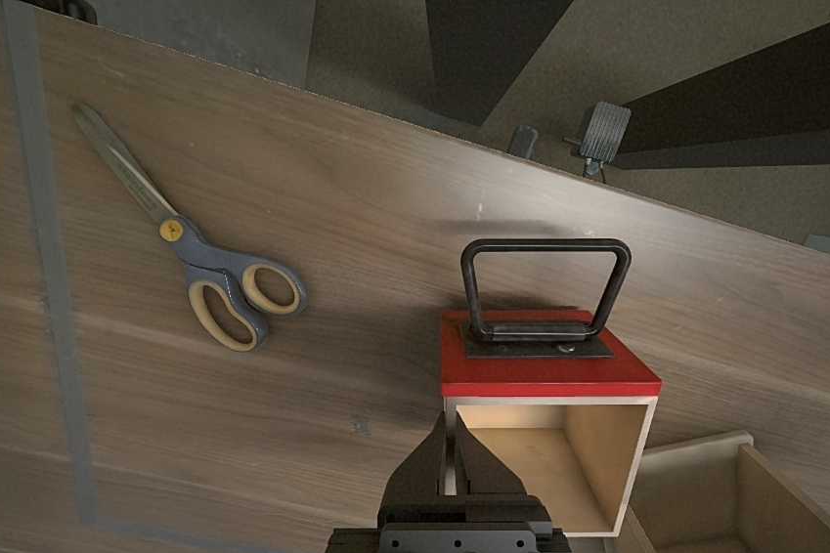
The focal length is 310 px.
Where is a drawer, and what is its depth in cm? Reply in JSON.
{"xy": [519, 364], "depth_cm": 17.7}
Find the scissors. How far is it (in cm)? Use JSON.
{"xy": [187, 236], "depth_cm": 22.7}
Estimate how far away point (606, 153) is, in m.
0.674
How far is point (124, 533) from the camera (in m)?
0.352
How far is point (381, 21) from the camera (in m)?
0.912
